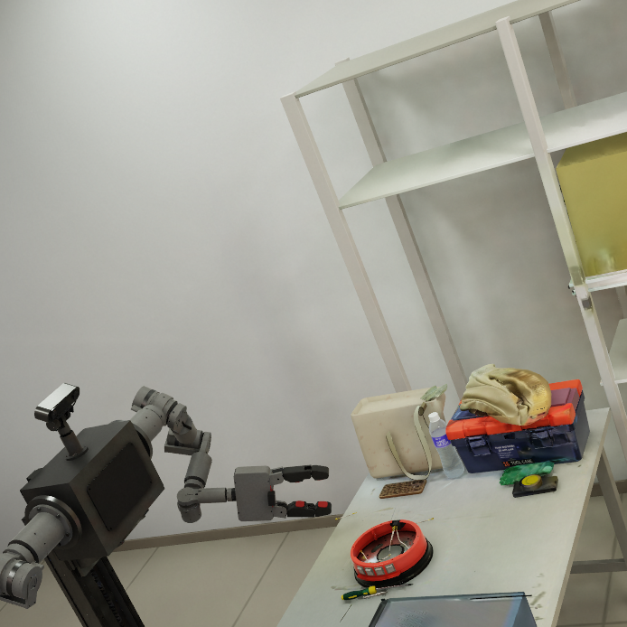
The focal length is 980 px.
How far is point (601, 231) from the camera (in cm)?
299.6
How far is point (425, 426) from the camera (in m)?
3.16
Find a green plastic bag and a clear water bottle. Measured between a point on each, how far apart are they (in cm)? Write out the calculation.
Green plastic bag: pixel (510, 477), depth ≈ 296.3 cm
Clear water bottle: pixel (437, 433), depth ≈ 306.9 cm
Difference in the image plane ≈ 24.2 cm
Depth difference = 306.9 − 296.3 = 10.6 cm
Straight-line distance = √(difference in the image plane² + depth difference²) = √(24.2² + 10.6²) = 26.4 cm
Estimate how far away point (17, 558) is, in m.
2.46
